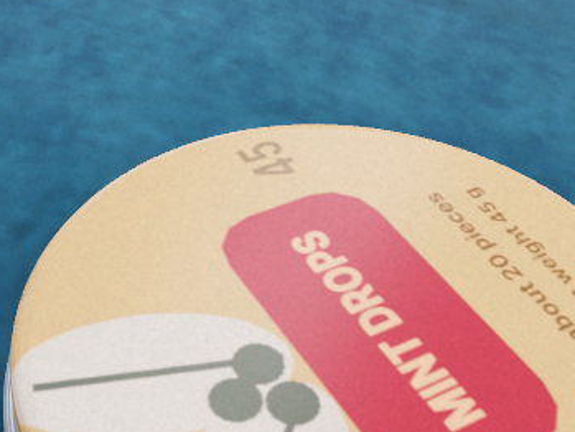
The range from the camera to the point at column 386, row 429 is 10.1 centimeters.
The point at column 114, row 37 and the point at column 238, row 10 sit about 2.6 centimeters from each other.
From where the picture was taken, the point at column 114, row 37 is about 19.3 centimeters away.
In this photo, of the point at column 238, row 10 and the point at column 112, row 144, the more distant one is the point at column 238, row 10.
The point at column 518, row 145 and the point at column 55, row 38 sit about 8.7 centimeters from each other.
The point at column 518, row 145 has a depth from the camera of 18.0 centimeters.
The point at column 55, row 38 lies at roughly 19.1 centimeters from the camera.
